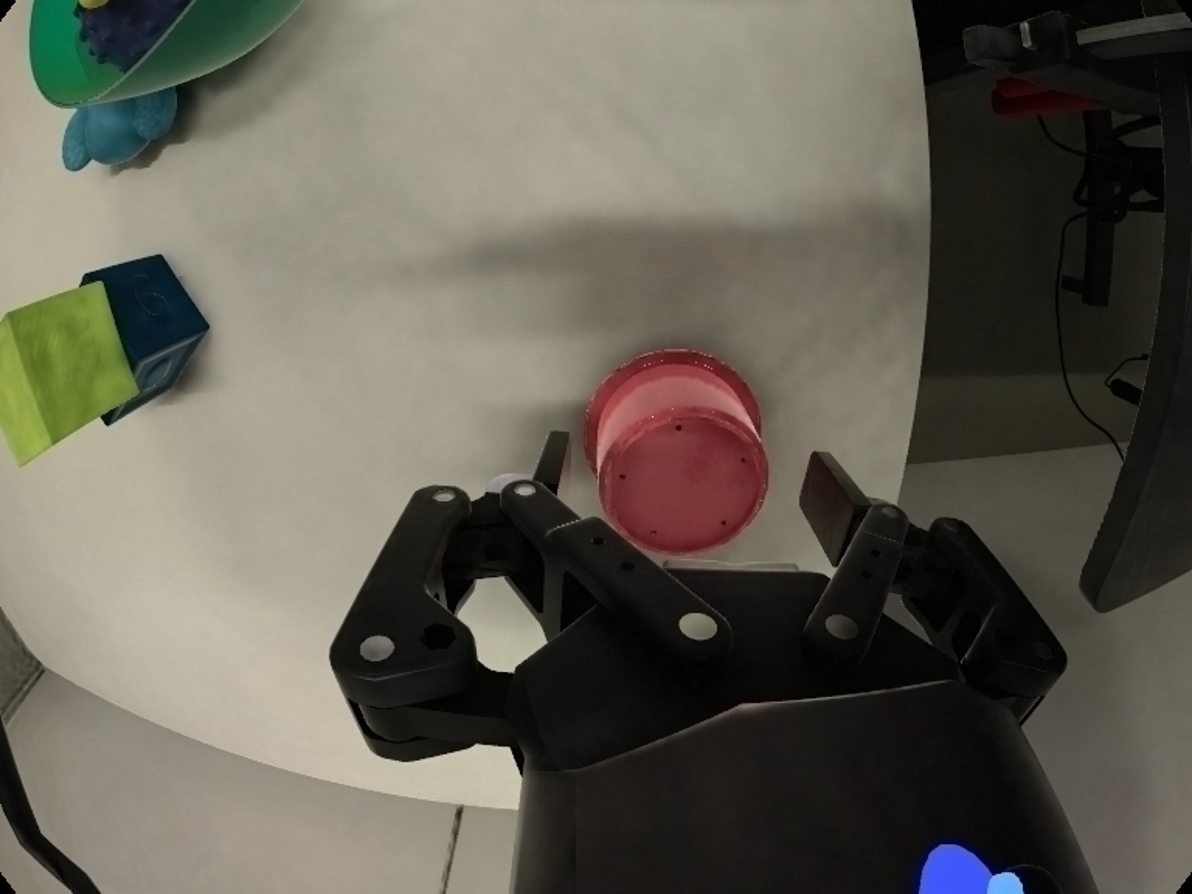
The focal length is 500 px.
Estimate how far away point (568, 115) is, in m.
0.159
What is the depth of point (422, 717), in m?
0.070
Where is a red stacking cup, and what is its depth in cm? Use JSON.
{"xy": [682, 474], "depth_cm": 15.6}
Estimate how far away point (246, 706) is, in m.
0.349
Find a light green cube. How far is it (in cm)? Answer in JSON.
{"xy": [56, 342], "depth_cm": 10.9}
